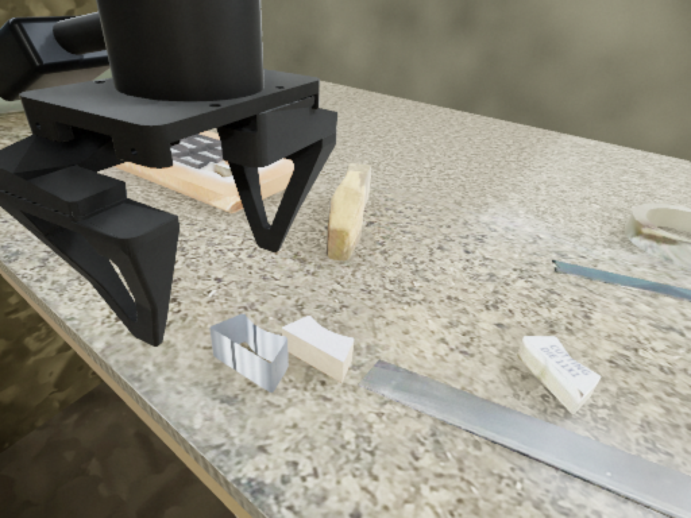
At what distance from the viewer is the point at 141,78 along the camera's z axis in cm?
14.8

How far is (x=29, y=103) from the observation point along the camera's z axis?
14.4 centimetres

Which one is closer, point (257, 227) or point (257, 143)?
point (257, 143)

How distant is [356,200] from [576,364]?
0.711 feet

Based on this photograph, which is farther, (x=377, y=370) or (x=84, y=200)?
(x=377, y=370)

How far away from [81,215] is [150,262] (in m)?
0.024

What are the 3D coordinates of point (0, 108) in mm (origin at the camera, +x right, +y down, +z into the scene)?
(-559, -244, 702)

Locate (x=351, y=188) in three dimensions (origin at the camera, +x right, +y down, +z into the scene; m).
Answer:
(0.006, -0.067, 0.411)

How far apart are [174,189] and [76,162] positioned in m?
0.343

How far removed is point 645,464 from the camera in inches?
8.97

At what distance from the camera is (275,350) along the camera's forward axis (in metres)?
0.269

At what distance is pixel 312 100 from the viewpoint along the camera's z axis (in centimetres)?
19.9

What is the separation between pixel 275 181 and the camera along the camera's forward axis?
48.8 cm

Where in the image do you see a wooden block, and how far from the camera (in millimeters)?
[350, 220], 372 millimeters

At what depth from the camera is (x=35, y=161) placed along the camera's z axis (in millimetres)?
146

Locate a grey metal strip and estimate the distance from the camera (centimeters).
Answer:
[629, 483], 21.8 centimeters

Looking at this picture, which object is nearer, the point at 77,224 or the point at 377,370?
the point at 77,224

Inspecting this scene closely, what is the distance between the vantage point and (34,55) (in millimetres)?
180

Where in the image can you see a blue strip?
(582, 273)

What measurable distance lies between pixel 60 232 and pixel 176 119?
0.069 metres
